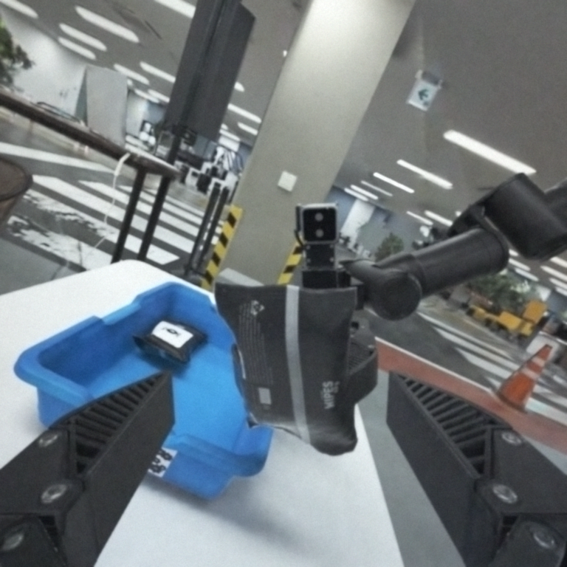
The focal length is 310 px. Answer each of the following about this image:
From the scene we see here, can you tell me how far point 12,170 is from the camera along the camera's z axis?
117.8 cm

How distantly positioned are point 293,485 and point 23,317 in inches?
16.56

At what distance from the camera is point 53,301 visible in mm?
480

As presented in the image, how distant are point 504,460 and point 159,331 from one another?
43.7 centimetres

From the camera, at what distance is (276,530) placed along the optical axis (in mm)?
302

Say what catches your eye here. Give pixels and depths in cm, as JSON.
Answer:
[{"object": "table", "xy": [158, 170], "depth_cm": 134.5}, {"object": "black packet", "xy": [283, 365], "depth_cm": 18.4}]

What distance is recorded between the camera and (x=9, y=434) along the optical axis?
277 mm

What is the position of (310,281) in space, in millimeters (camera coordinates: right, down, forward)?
(33, -2, 369)

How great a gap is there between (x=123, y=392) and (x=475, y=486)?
0.12 m

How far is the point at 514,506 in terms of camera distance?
0.07 m

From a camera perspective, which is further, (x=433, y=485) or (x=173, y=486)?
(x=173, y=486)

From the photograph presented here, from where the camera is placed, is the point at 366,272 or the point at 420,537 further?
the point at 420,537

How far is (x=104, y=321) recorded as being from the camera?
0.37 m

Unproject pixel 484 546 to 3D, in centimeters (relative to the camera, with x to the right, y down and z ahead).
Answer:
(4.7, 6.2, 7.2)

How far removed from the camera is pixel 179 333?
47.3 cm

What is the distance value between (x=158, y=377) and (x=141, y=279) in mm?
619

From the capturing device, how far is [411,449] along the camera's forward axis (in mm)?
112

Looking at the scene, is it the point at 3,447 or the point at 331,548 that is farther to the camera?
the point at 331,548
